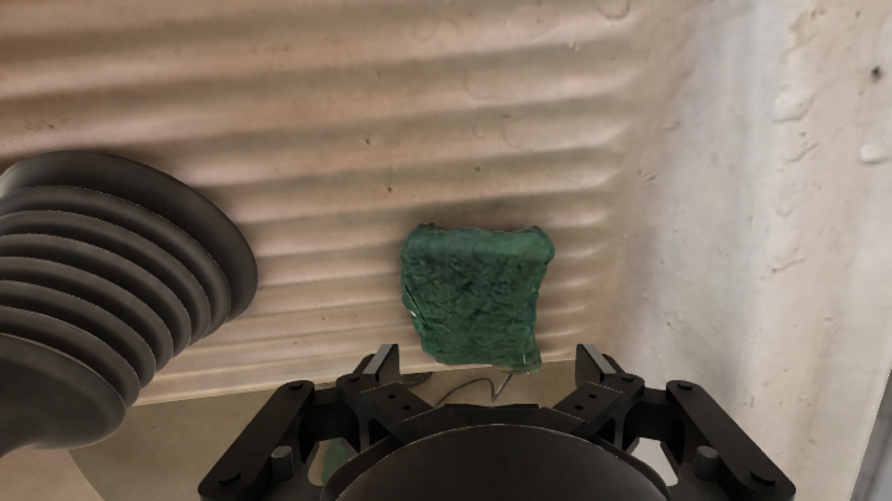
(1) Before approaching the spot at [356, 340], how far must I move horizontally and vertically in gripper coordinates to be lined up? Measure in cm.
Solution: 8.6 to the left, then 1.4 down
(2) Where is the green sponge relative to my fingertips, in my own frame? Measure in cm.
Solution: 1.7 to the left, then 2.3 up, then 2.5 forward
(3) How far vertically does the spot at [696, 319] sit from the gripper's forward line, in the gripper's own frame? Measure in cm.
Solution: 1.8 up
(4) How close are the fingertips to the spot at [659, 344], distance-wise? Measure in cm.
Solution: 11.2
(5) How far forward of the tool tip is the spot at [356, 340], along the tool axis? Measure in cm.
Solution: 6.5
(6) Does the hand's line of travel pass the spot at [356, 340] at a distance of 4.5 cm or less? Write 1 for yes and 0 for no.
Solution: 0
